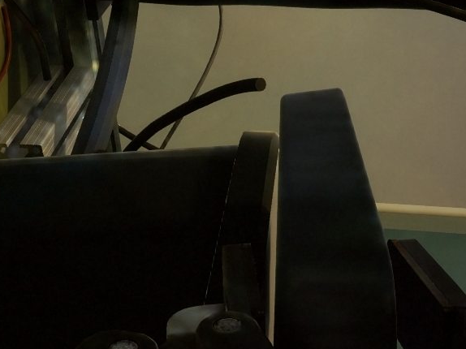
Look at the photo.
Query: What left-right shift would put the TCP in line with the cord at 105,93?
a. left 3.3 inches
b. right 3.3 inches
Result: a
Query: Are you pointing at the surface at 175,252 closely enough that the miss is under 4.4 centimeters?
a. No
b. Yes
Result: a
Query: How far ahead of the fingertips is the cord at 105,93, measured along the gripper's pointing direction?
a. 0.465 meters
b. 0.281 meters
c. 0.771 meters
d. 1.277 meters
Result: b
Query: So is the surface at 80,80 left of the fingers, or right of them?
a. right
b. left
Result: b
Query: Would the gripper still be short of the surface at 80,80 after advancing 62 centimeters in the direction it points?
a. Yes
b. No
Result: b
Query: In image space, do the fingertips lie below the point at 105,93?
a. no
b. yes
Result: b
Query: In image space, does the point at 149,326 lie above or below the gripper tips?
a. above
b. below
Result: b
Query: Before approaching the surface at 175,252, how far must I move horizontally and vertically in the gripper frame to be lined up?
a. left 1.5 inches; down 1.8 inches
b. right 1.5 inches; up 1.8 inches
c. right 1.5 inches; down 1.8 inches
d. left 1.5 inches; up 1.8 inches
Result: a
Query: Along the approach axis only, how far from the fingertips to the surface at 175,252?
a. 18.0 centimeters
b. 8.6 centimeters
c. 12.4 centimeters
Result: c
